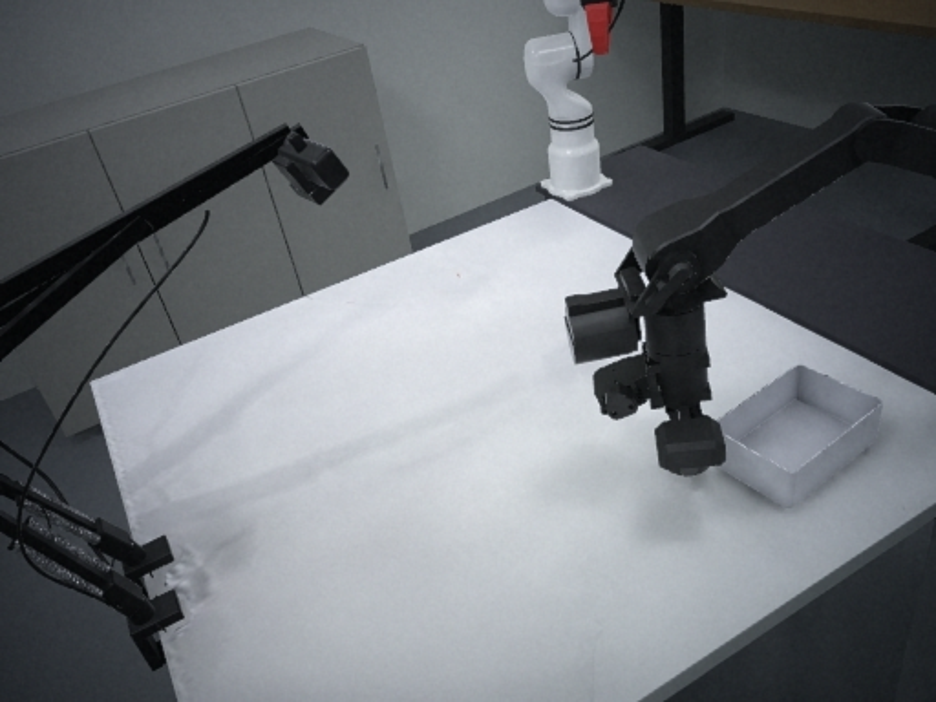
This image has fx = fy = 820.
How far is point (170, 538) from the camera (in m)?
0.949
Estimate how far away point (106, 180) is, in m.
2.152
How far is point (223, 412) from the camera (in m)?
1.142
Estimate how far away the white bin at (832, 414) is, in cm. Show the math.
Physical size ≈ 16.8 cm
Edges: (736, 478), (851, 385)
Size in the image = √((851 − 736)² + (478 − 385)²) = 148 px
Distance from the camera = focal length × physical size / size in the image = 820 × 16.8 / 148 = 93.1 cm
